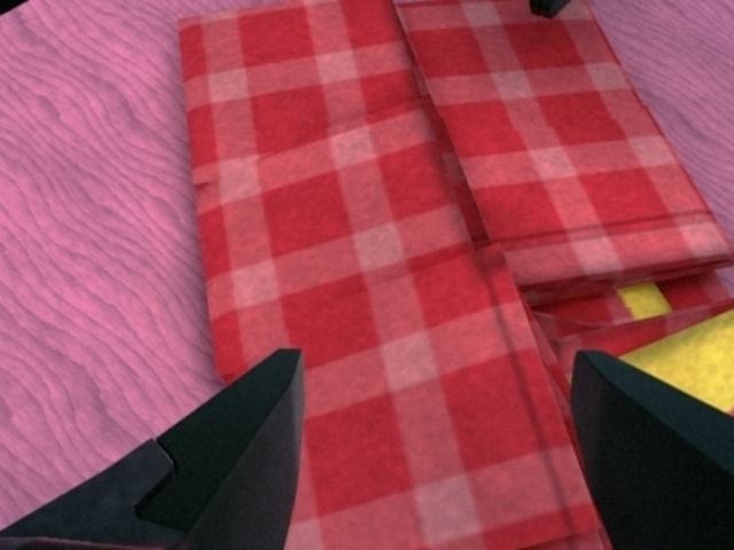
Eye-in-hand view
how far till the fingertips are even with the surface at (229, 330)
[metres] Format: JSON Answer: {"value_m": 0.100}
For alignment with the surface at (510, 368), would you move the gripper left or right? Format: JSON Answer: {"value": "right"}
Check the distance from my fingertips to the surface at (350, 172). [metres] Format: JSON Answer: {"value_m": 0.137}
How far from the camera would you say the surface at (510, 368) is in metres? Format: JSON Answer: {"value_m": 0.187}
